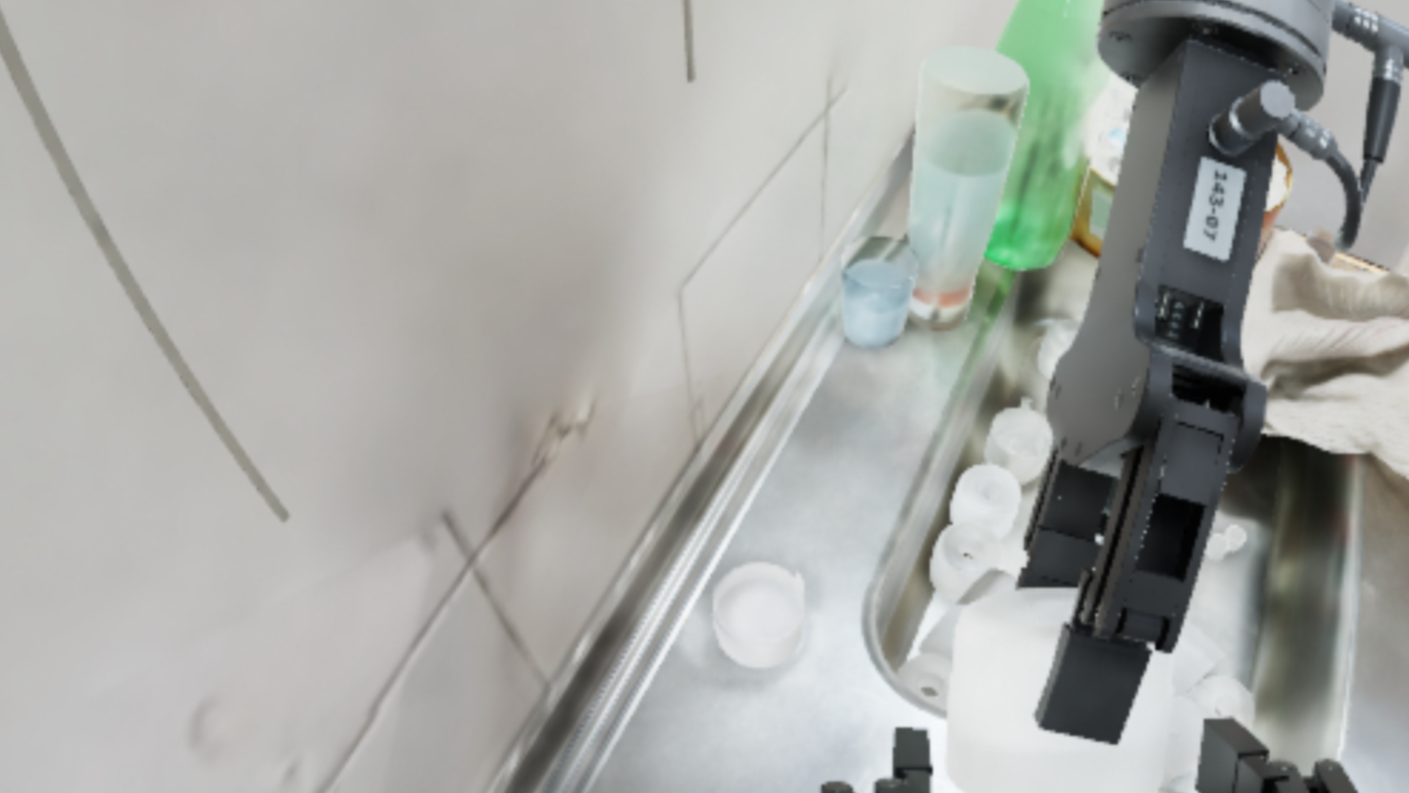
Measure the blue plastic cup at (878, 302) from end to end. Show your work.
Actual size ≈ 8.4 cm
Opposite edges: (878, 236), (878, 348)
Size in the image = 348 - 236 = 112 px
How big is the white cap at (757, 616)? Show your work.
Actual size ≈ 6.2 cm
Opposite edges: (757, 561), (757, 667)
Size in the image = 667 - 561 = 106 px
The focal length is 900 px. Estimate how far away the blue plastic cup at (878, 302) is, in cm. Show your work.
Depth = focal length * actual size / size in the image = 900 * 8.4 / 112 = 67.5 cm
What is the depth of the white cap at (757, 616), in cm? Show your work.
Depth = focal length * actual size / size in the image = 900 * 6.2 / 106 = 52.6 cm
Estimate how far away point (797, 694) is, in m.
0.514
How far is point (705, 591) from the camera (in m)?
0.553
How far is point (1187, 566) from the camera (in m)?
0.152
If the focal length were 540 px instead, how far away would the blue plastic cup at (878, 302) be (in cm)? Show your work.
Depth = focal length * actual size / size in the image = 540 * 8.4 / 112 = 40.5 cm
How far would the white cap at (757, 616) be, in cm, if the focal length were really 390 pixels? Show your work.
Depth = focal length * actual size / size in the image = 390 * 6.2 / 106 = 22.8 cm
